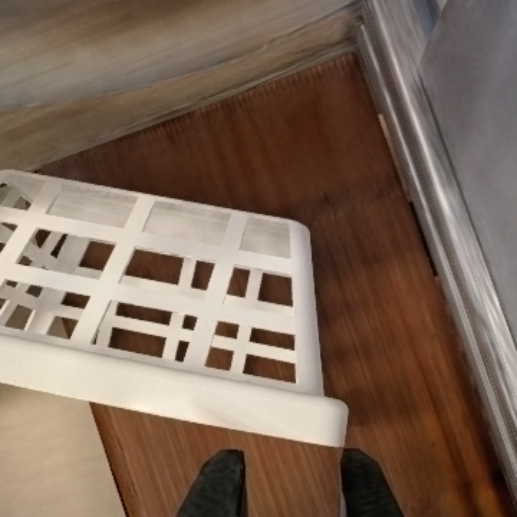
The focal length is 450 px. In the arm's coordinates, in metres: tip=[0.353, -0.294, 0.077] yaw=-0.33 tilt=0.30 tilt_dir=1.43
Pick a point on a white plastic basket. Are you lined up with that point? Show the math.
White plastic basket: pixel (231, 234)
Where the gripper would land: (304, 414)
Error right in the picture ≈ -0.020 m
Error up in the picture ≈ 0.077 m
Picture right, in the arm's axes = (cos(yaw), sin(yaw)) = (cos(-0.33), sin(-0.33)) = (0.946, -0.324)
Picture up, in the arm's axes = (-sin(yaw), cos(yaw)) = (0.324, 0.946)
Move = error right × picture right + error up × picture up = -0.020 × (0.946, -0.324) + 0.077 × (0.324, 0.946) = (0.006, 0.079) m
New position = tip + move = (0.353, -0.294) + (0.006, 0.079) = (0.359, -0.215) m
Distance to move = √(0.006² + 0.079²) = 0.079 m
Lined up (within 0.02 m)? 0.079 ≥ 0.02, so no
